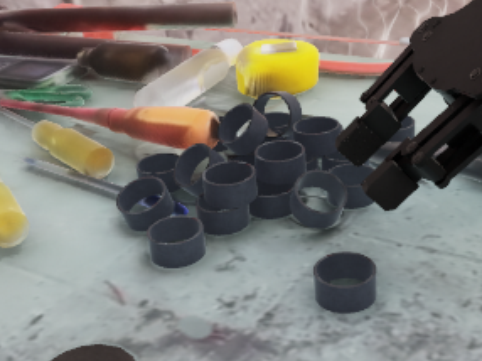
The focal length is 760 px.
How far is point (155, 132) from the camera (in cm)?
48.8
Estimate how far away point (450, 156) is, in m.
0.328
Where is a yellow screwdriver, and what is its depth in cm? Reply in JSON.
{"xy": [90, 152], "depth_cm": 47.8}
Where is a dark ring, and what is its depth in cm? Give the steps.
Location: (128, 193)
Endpoints: (122, 215), (168, 189)
Size in the image = √((168 − 122)² + (215 − 189)²) = 53 px
Physical size ≈ 2.9 cm
Depth = focal length × physical size ÷ size in the image = 760 × 2.9 ÷ 53 = 41.6 cm
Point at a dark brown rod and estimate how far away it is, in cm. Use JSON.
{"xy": [44, 22], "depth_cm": 71.1}
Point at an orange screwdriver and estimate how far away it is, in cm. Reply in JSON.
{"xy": [198, 122], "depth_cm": 46.8}
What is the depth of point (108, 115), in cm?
52.4
